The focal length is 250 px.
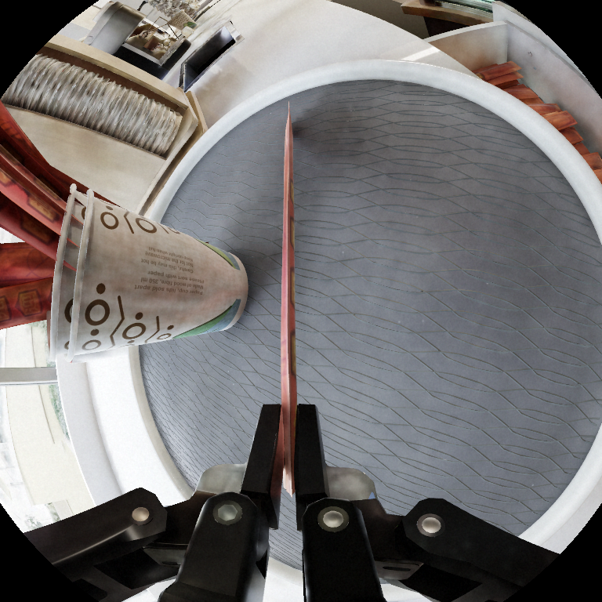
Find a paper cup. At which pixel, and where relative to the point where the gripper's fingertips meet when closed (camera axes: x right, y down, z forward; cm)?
(71, 226), offset (-8.4, -7.3, -1.7)

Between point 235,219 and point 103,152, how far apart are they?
0.690 ft

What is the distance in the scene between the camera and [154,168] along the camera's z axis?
0.25 m

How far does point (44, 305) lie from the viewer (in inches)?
3.65

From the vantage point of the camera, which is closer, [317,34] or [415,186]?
[415,186]

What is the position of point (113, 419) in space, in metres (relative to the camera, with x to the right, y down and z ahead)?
(-0.432, 0.273, 0.415)

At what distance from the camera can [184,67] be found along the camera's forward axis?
39.7cm

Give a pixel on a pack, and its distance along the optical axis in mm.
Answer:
(289, 278), 92 mm

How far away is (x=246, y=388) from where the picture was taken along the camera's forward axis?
16.4cm

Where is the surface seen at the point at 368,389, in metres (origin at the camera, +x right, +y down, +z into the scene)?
(0.035, 0.046, 0.122)

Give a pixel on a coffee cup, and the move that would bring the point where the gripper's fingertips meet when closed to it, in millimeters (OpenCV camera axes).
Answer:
[156,299], offset (-64, -45, 22)

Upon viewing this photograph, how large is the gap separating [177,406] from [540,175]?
0.33 metres

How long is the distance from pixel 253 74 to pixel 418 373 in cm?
37.9

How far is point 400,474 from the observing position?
106 mm

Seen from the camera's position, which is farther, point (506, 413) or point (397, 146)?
point (397, 146)

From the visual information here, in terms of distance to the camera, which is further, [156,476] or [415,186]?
[156,476]

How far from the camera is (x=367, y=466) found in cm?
11.6

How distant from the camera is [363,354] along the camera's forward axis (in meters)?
0.12

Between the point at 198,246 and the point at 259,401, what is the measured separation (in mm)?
107

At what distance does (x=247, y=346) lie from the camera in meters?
0.17
